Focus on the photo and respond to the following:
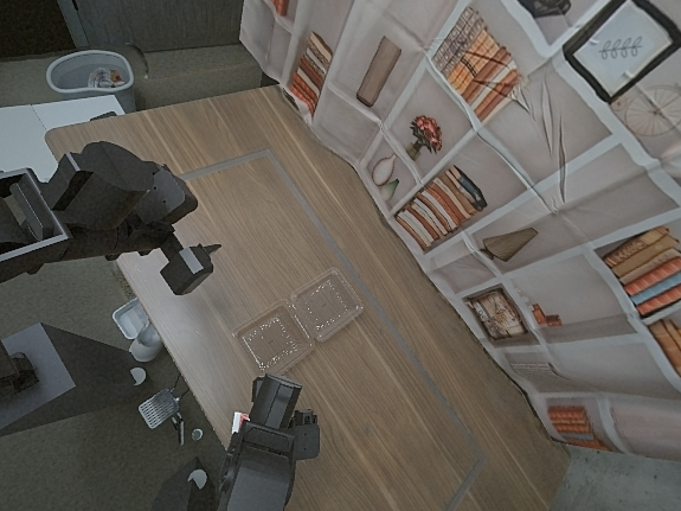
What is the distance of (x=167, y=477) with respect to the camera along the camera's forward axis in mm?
1242

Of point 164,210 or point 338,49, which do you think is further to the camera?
point 338,49

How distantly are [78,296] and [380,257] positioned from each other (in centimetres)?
132.4

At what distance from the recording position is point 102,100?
136.3 cm

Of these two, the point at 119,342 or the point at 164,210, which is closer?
the point at 164,210

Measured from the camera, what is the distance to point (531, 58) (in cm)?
51.4

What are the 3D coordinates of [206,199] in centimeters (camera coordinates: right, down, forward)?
(-34.1, -14.3, 78.7)

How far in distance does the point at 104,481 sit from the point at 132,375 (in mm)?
503

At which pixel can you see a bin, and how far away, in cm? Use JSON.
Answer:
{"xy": [79, 71], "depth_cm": 142.6}

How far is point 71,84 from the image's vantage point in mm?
1429

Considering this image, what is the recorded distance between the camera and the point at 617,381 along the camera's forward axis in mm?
644

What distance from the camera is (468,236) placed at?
774 mm

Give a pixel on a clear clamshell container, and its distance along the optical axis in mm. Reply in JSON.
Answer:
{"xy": [262, 355], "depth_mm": 703}

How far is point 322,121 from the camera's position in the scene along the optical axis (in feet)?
3.02

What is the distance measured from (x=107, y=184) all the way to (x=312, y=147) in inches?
30.31

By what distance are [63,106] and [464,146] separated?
161.4cm

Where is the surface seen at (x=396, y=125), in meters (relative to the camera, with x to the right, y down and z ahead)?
(0.144, -0.335, 0.783)

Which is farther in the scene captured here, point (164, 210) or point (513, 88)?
point (513, 88)

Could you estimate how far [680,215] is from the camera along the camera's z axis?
1.559 feet
